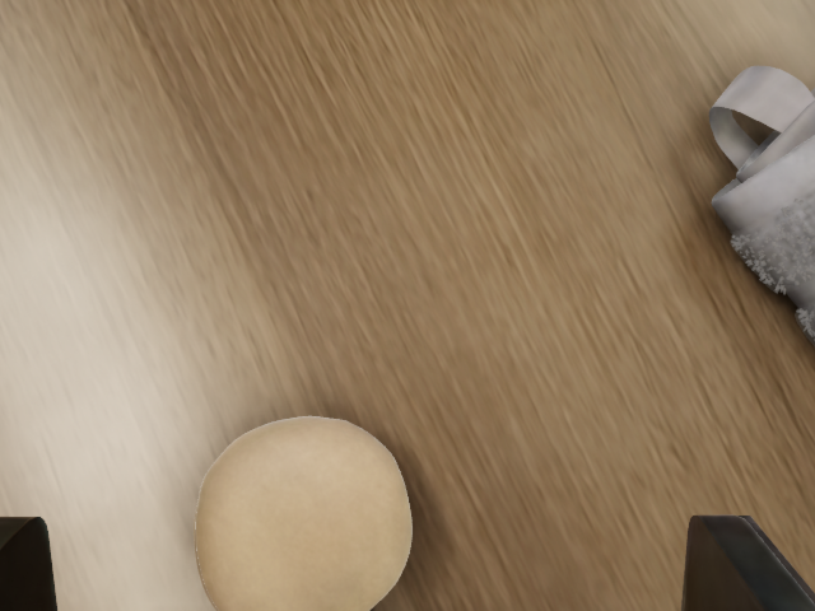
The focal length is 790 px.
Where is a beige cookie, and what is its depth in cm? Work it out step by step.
Position in the image: (336, 526)
Edge pixels: (195, 513), (411, 513)
Span in the image = 411 - 195 = 216 px
Actual span ≈ 5.1 cm
Distance = focal length × actual span / span in the image = 790 × 5.1 / 216 = 18.7 cm
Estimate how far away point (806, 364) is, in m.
0.222
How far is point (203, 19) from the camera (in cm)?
23.5
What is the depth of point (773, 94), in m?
0.212
